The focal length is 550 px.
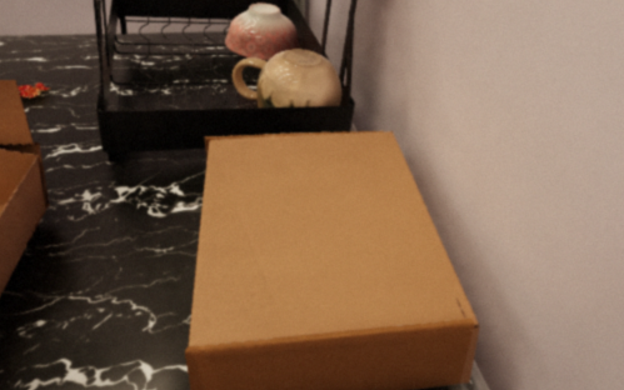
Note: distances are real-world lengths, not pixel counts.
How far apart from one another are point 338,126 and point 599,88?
390mm

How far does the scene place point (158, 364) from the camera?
1.321 feet

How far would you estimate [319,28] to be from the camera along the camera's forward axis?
38.17 inches

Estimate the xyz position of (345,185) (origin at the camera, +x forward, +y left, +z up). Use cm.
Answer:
(47.7, -3.0, 0.9)

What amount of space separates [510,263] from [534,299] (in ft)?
0.113

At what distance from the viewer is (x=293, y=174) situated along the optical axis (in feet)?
1.608

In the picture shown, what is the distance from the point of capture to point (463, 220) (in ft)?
1.524

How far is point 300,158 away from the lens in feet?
1.681

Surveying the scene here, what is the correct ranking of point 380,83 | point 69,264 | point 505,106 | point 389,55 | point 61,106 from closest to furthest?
point 505,106 < point 69,264 < point 389,55 < point 380,83 < point 61,106

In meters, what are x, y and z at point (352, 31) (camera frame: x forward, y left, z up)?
(0.626, -0.047, 0.190)

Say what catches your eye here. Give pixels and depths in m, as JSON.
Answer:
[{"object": "brown cardboard box", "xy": [314, 234], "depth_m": 0.424}, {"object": "black dish rack", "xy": [140, 128], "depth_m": 0.592}, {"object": "beige cup", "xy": [317, 78], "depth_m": 0.621}]

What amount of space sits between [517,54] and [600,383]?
20.8 centimetres

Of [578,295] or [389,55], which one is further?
[389,55]

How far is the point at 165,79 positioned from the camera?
31.86 inches

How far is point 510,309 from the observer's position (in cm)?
40.0

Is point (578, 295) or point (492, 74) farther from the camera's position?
point (492, 74)

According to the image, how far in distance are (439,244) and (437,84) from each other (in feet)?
0.512

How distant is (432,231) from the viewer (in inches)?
16.85
